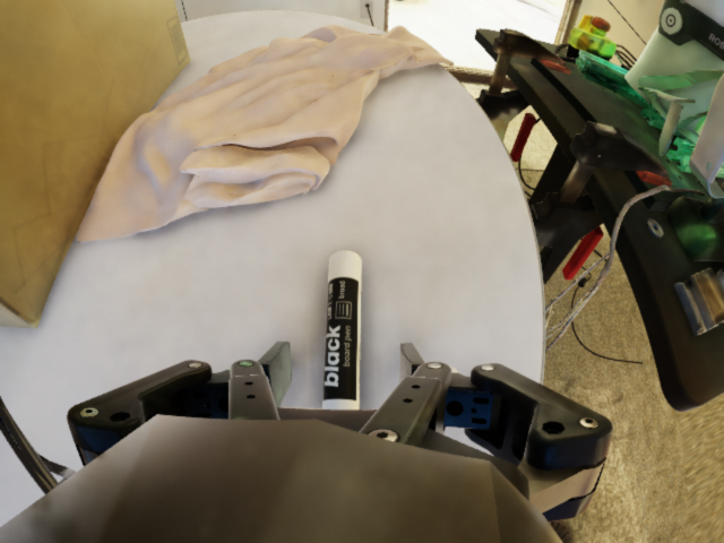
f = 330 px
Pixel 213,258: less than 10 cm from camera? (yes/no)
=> no
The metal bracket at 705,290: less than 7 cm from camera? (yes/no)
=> no
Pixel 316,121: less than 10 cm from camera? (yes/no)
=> no
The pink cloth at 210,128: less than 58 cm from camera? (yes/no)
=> yes
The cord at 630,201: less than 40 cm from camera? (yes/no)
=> yes
